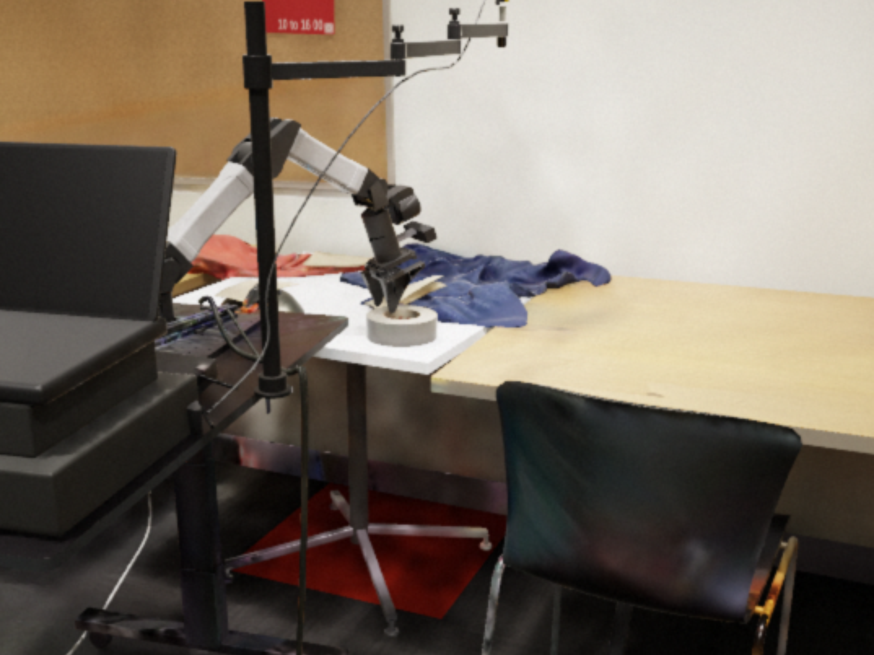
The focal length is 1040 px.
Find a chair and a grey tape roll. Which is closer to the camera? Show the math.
Chair: pixel (646, 510), depth ~ 158.4 cm
Grey tape roll: pixel (393, 331), depth ~ 209.0 cm
Depths: 158.4 < 209.0
Closer: chair
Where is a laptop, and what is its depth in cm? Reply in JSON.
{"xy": [80, 250], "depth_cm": 140.3}
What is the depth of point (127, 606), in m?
2.55
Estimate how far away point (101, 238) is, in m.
1.40
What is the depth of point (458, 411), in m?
2.96
